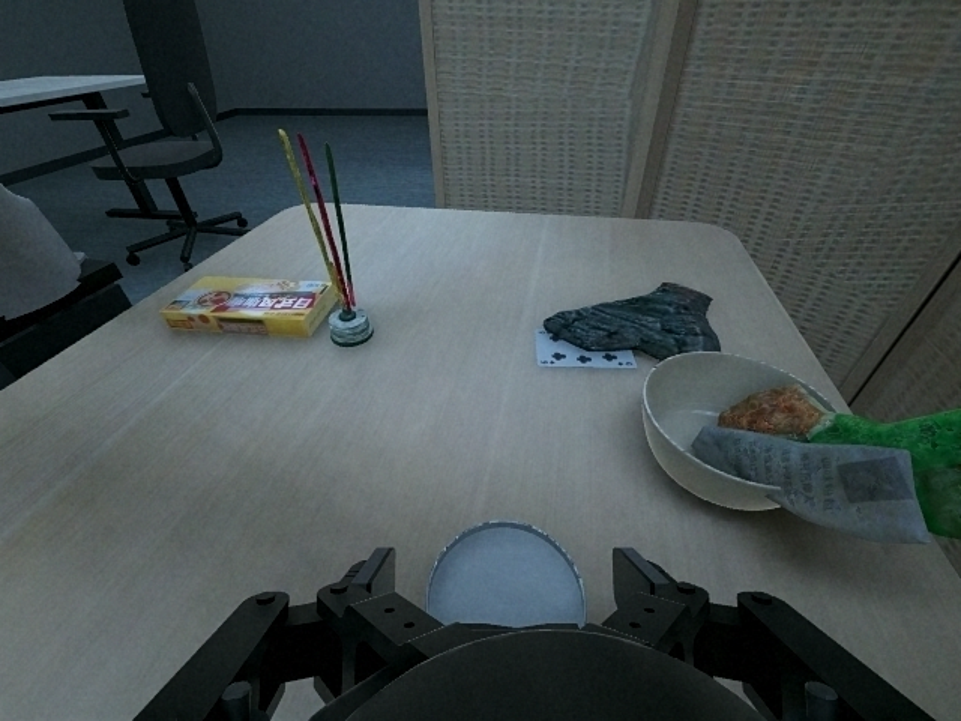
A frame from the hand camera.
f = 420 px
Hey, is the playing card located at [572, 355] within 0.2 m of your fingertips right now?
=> no
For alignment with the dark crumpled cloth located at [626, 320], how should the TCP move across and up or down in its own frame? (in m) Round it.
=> 0.13 m right, then 0.14 m up
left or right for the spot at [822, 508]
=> right
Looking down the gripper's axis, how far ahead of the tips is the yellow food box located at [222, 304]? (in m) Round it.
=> 0.24 m
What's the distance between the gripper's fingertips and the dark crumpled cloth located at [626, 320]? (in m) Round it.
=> 0.29 m
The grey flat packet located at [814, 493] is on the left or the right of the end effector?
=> right
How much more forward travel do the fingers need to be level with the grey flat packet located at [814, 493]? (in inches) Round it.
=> 1 in
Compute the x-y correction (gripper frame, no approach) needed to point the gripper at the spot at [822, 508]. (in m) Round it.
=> 0.15 m right, then 0.02 m up
